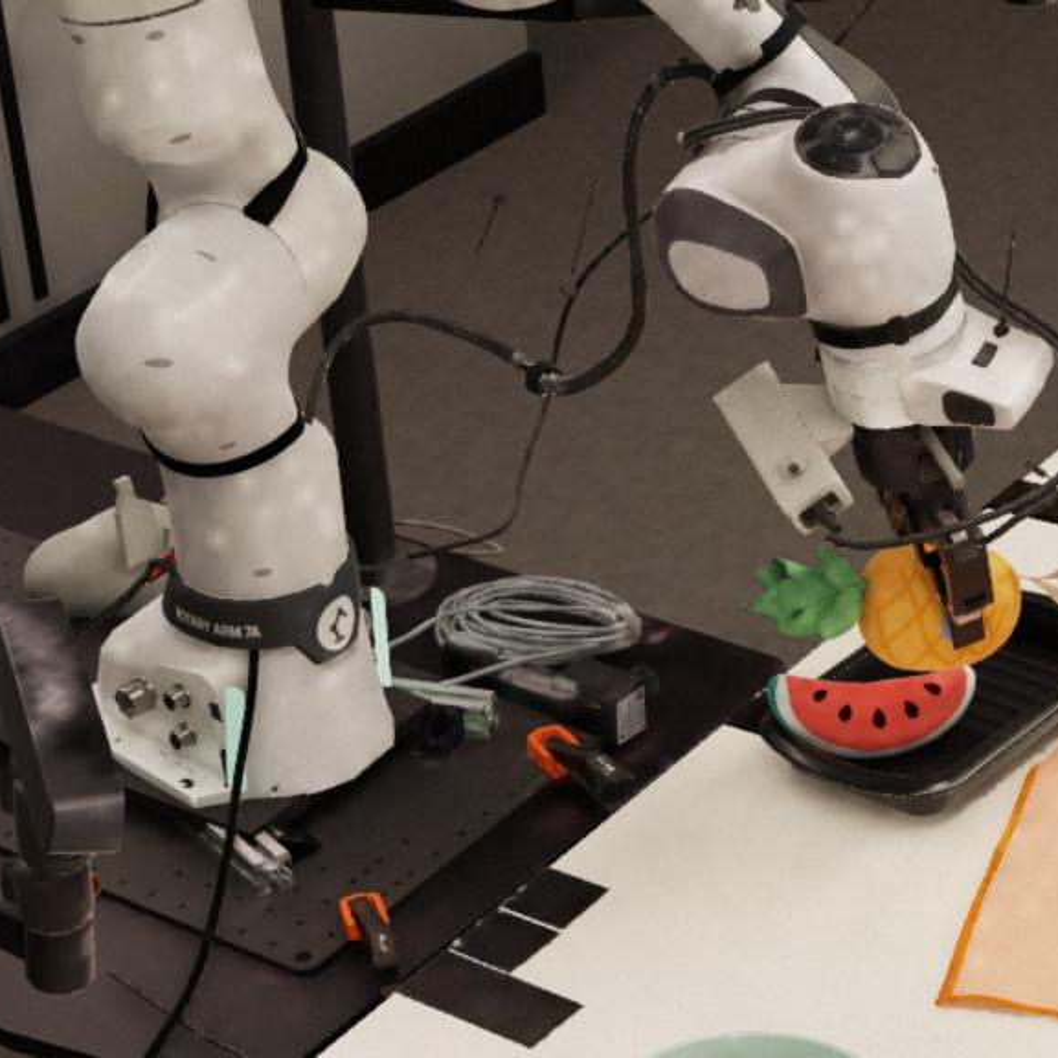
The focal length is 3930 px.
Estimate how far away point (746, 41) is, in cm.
230.2
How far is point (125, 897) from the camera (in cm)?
249.2
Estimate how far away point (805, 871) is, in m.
2.404
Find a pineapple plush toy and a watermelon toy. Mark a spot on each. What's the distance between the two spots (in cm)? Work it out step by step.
Pineapple plush toy: at (884, 616), depth: about 237.7 cm
Watermelon toy: at (930, 709), depth: about 249.1 cm
Difference in the image plane: about 7.1 cm
Depth difference = 249.1 - 237.7 = 11.4 cm
Straight-line distance = sqrt(difference in the image plane^2 + depth difference^2) = sqrt(7.1^2 + 11.4^2) = 13.4 cm
